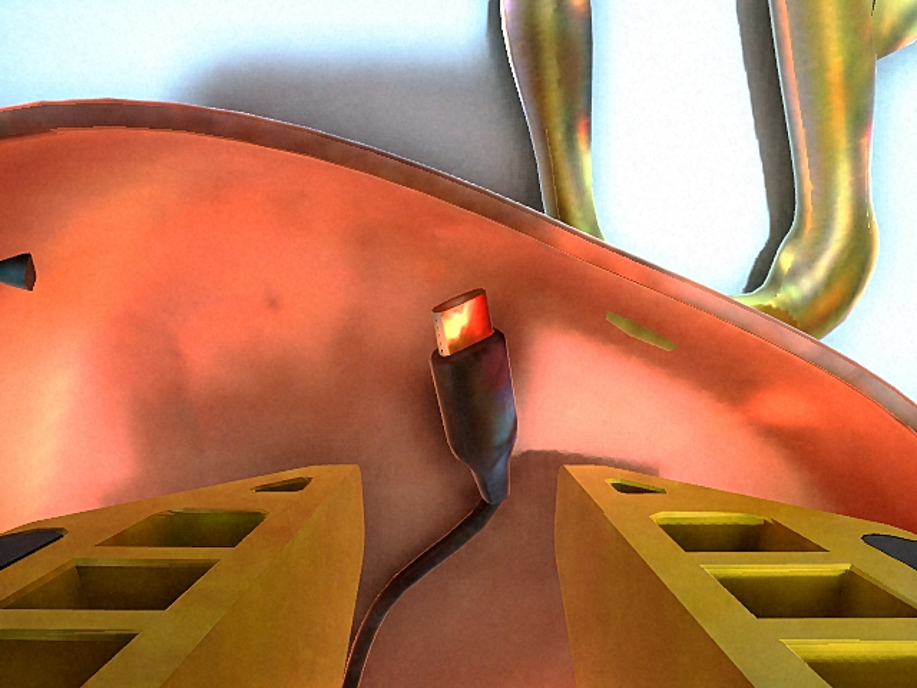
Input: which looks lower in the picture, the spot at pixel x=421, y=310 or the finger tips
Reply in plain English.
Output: The finger tips are lower in the picture.
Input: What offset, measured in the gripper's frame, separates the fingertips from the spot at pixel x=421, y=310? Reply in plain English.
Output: 0.5 cm left, 2.2 cm up and 1.3 cm forward to reach the spot at pixel x=421, y=310.
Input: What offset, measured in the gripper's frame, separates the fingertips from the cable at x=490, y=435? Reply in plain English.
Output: 0.5 cm right, 0.6 cm up and 0.6 cm forward to reach the cable at x=490, y=435.
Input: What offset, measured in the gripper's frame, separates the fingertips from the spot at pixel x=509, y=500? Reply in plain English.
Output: 0.9 cm right, 1.1 cm down and 1.3 cm forward to reach the spot at pixel x=509, y=500.
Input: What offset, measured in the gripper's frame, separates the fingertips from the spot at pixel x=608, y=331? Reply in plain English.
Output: 2.1 cm right, 2.0 cm up and 1.0 cm forward to reach the spot at pixel x=608, y=331.
